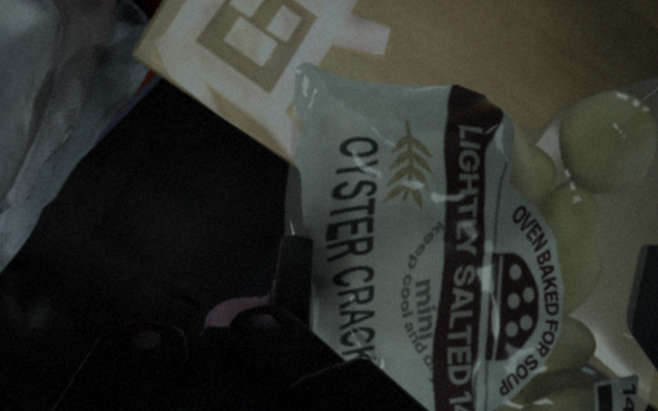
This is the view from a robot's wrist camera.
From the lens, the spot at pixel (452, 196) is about 13.4 centimetres away.
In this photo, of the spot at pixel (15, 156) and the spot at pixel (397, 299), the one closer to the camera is the spot at pixel (397, 299).
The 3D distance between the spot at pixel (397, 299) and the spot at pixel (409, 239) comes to 1.5 centimetres.
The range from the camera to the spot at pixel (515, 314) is 14.5 centimetres.
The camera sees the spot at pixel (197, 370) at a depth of 11.3 centimetres.
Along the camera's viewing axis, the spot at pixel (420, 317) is 14.9 centimetres out.
